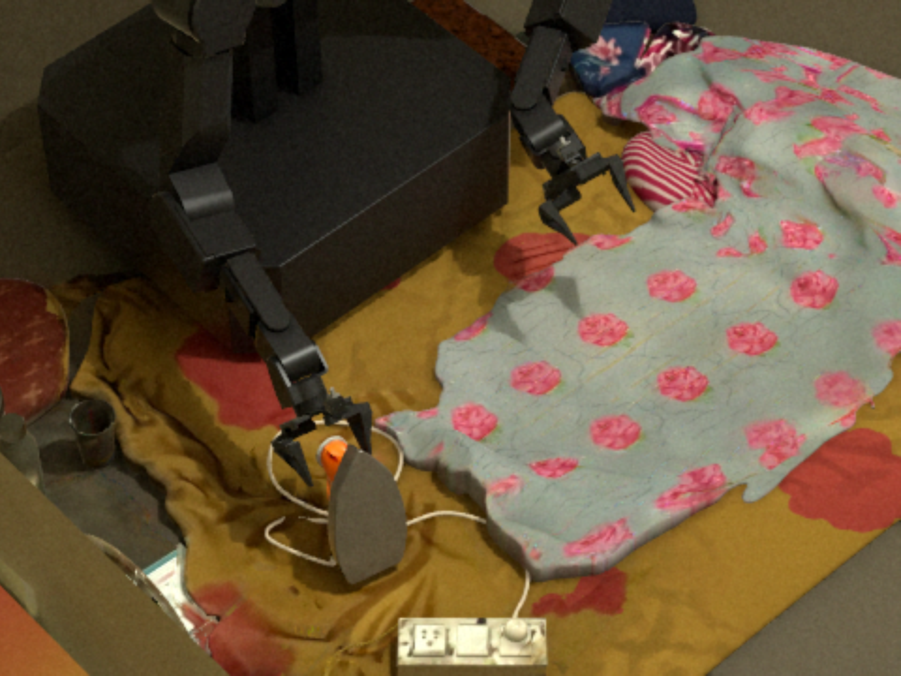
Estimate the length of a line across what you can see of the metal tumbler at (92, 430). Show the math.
Real span ≈ 10.7 cm
Edge pixels: (92, 400), (92, 467)
Span in the image = 467 − 400 = 67 px
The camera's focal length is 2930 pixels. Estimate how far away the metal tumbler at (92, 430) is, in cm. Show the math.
Depth = focal length × real span / span in the image = 2930 × 10.7 / 67 = 467.9 cm
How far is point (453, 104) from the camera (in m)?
4.741
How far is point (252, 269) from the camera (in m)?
4.413
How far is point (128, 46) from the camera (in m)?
4.866
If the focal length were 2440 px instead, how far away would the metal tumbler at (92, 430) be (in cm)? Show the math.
Depth = focal length × real span / span in the image = 2440 × 10.7 / 67 = 389.7 cm
